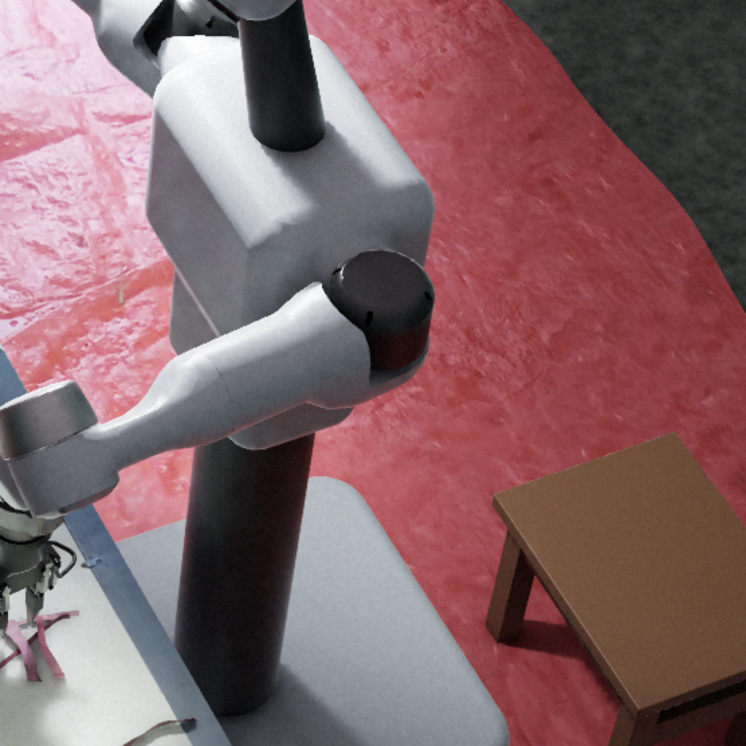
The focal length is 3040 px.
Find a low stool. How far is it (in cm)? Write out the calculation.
Pixel: (631, 558)
Edge pixels: (576, 465), (671, 737)
Size in pixels = √((671 - 576)² + (737 - 465)²) = 288 px
Physical size ≈ 36.5 cm
Distance from the camera = focal length · physical size / size in pixels = 3040 · 36.5 / 288 = 385.3 cm
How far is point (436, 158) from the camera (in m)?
4.595
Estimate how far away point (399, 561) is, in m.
3.789
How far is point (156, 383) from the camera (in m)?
2.804
